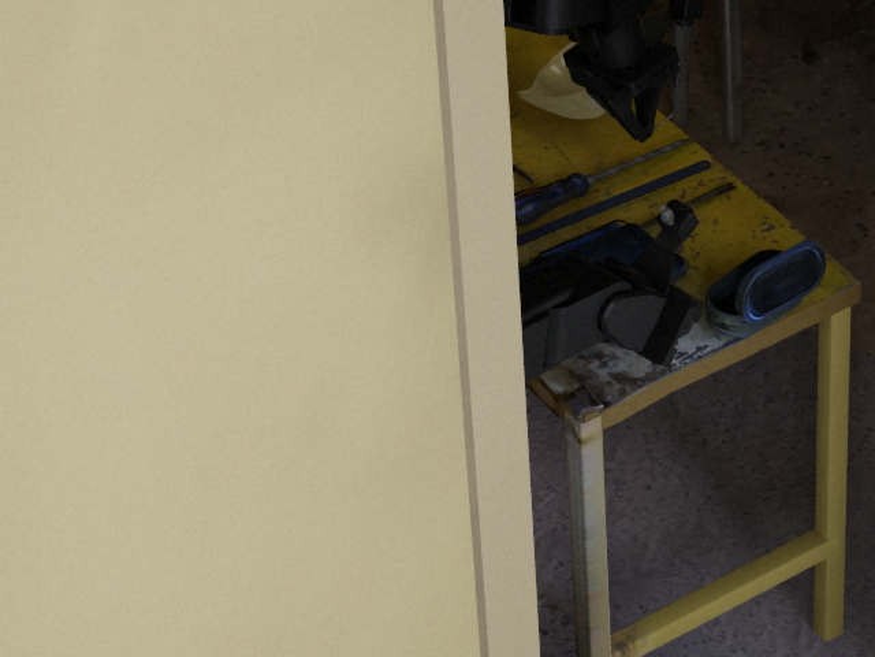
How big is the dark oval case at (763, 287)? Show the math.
Physical size: about 12.9 cm
Opposite edges: (709, 324), (822, 248)
Size in pixels = sqrt((822 - 709)^2 + (324 - 248)^2) = 136 px
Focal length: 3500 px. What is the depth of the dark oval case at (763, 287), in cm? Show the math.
Depth = focal length * physical size / size in pixels = 3500 * 12.9 / 136 = 332.0 cm
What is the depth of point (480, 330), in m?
2.057
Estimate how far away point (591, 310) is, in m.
3.046
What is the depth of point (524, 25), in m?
3.274
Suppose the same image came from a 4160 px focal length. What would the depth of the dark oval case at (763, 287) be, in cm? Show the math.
Depth = focal length * physical size / size in pixels = 4160 * 12.9 / 136 = 394.6 cm
